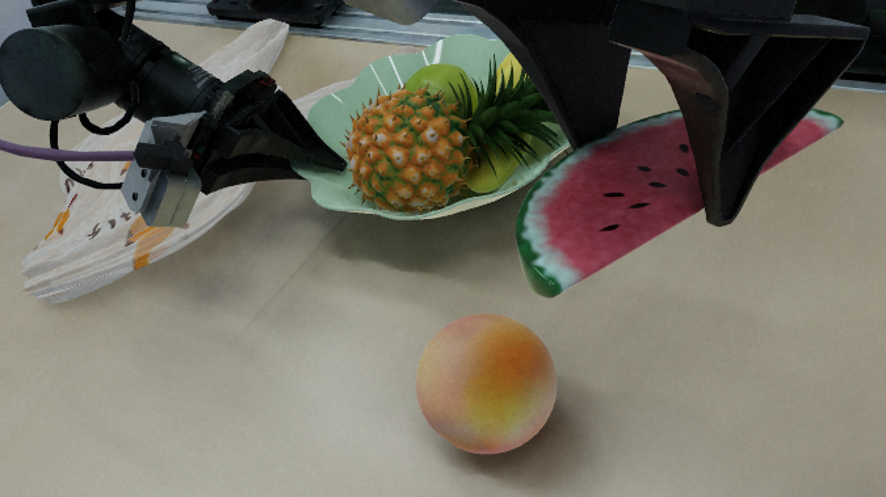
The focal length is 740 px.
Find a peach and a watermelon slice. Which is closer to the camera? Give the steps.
Peach: at (466, 399), depth ≈ 37.0 cm
Watermelon slice: at (641, 202), depth ≈ 27.4 cm
Compare the depths: 27.4 < 37.0
Closer to the camera: watermelon slice
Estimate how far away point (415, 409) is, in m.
0.45
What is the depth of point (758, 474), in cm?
36.9
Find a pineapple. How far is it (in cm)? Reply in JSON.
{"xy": [400, 127], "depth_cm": 50.2}
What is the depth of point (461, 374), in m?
0.37
